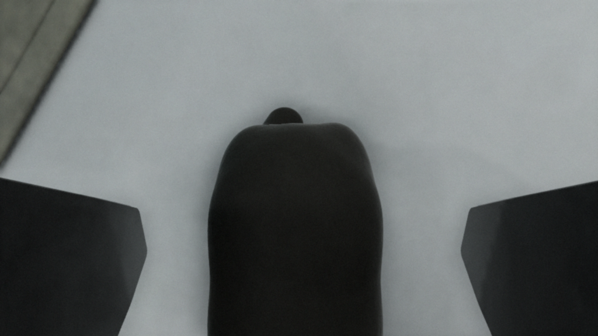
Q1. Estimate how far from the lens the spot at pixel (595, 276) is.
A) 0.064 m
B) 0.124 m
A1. A

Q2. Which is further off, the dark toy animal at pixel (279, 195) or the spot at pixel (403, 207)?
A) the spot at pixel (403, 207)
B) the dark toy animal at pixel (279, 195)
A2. A

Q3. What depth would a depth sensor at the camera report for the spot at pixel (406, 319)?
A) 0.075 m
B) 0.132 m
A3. B

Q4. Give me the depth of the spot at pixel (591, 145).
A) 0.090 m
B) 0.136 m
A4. B

